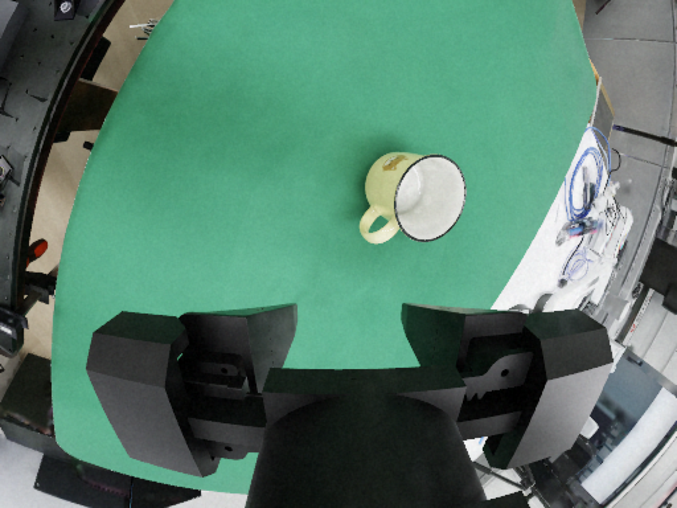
Give me the side offset to the yellow mug at (392,195), measured from the fingertips. Answer in mm.
Just about 48 millimeters to the right.
Needed: the hand-frame displacement taking the fingertips to pixel (58,110). Answer in mm.
Move the gripper 289 millimeters to the left, 167 millimeters up and 61 millimeters forward.
In the left-right direction, how far is pixel (337,94) from the fingers, in mm?
About 7 millimeters to the left, I think.
Along the gripper's forward direction, how far do the fingertips have left to the yellow mug at (392,195), in mm?
Still 149 millimeters.
Estimate the straight-line distance from the gripper tips to pixel (347,150). Answer in mm.
It's 229 millimeters.
